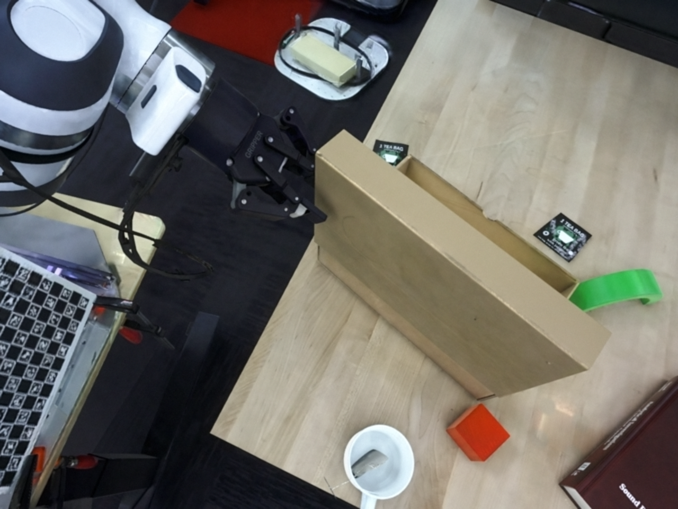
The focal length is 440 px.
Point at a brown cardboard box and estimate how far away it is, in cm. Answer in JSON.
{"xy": [431, 241], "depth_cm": 41.5}
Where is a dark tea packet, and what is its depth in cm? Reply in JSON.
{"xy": [558, 232], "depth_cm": 75.5}
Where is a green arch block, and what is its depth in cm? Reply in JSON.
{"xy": [645, 286], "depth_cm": 64.9}
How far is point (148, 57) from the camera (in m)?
0.362
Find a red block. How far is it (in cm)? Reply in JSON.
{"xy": [486, 435], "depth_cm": 57.0}
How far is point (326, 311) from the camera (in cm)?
68.3
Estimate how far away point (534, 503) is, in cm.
58.6
